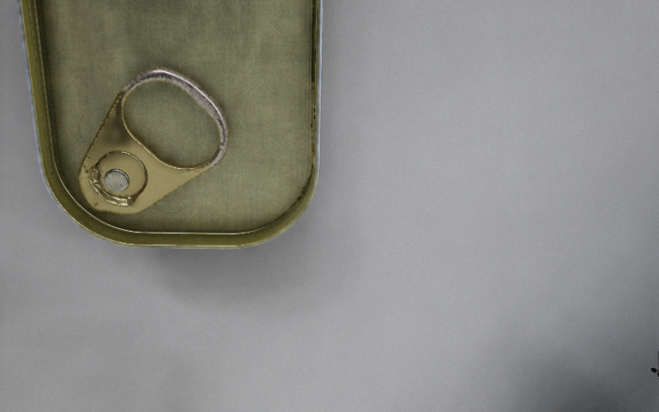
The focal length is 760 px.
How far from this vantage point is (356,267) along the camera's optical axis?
0.215 m

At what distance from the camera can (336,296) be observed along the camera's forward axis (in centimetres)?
21.9

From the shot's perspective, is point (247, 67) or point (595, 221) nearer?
point (247, 67)

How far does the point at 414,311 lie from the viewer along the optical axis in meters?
0.221

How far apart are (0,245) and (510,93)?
0.476 ft

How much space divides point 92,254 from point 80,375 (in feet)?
0.135

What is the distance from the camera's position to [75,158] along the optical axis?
15.3 centimetres

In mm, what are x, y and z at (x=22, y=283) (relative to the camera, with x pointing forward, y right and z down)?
(216, -87, 22)

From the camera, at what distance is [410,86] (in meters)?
0.196

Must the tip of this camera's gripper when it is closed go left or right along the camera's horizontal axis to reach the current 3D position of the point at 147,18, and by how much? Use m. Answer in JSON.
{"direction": "left", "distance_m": 0.032}

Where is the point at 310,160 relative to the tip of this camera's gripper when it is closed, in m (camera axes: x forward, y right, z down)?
(0.040, -0.002, -0.022)

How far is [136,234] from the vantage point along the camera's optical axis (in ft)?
0.522

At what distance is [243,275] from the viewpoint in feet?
0.708

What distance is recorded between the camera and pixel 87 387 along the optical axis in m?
0.230

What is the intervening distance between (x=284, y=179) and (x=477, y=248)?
79 mm

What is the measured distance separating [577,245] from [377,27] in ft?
0.273

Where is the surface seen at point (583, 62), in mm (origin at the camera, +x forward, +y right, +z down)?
(194, 65, -37)

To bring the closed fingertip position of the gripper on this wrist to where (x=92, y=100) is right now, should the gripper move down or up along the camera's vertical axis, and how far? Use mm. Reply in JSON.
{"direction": "up", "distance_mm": 33}

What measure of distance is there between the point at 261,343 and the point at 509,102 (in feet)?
0.324

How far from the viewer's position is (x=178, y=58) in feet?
0.476

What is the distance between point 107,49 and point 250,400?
0.415 ft

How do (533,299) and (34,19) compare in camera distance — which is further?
(533,299)

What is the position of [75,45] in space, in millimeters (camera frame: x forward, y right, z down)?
(145, -48, -31)

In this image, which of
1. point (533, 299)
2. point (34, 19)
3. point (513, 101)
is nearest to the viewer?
point (34, 19)

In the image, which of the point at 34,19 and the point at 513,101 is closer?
the point at 34,19

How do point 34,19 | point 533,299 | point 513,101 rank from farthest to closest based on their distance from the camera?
point 533,299 > point 513,101 > point 34,19

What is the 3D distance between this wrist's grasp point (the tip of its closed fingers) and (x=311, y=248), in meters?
0.099
